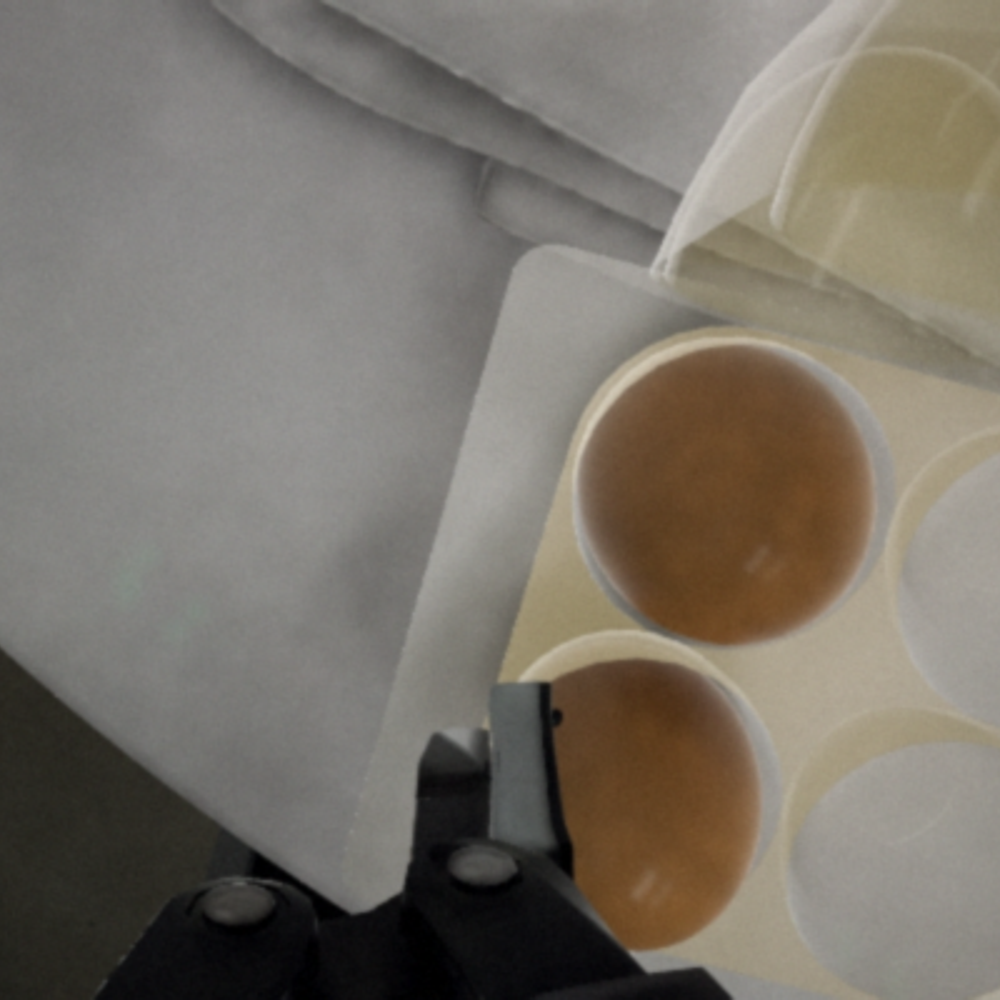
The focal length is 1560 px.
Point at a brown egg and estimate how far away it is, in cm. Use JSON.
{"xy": [726, 521], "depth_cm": 19.8}
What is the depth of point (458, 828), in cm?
13.5
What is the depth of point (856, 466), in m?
0.208
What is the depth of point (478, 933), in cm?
11.1
